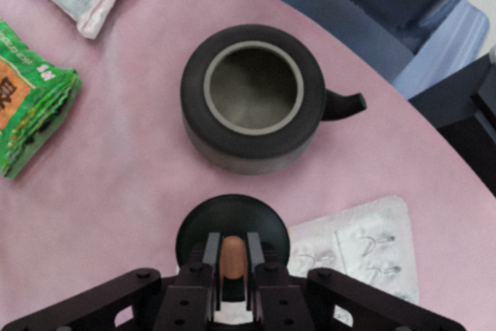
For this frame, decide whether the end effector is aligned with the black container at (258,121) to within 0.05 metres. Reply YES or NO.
NO
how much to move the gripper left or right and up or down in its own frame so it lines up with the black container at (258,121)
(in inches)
right: 0.7 inches and up: 2.4 inches
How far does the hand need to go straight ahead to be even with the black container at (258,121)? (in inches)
3.8 inches
